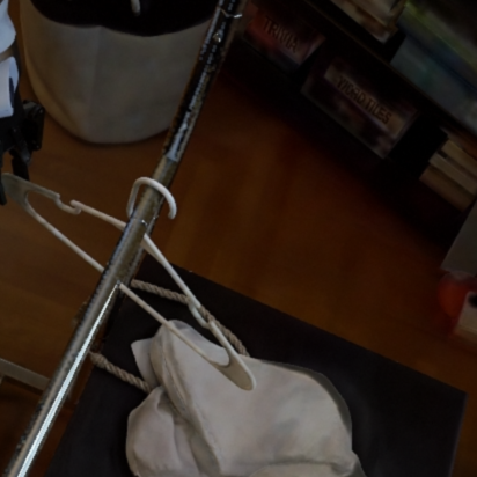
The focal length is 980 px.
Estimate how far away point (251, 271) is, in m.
2.07
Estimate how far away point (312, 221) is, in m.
2.18
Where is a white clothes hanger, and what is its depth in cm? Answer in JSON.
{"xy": [239, 376], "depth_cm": 119.9}
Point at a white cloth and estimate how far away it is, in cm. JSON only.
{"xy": [250, 447], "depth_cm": 133.0}
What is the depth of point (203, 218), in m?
2.09
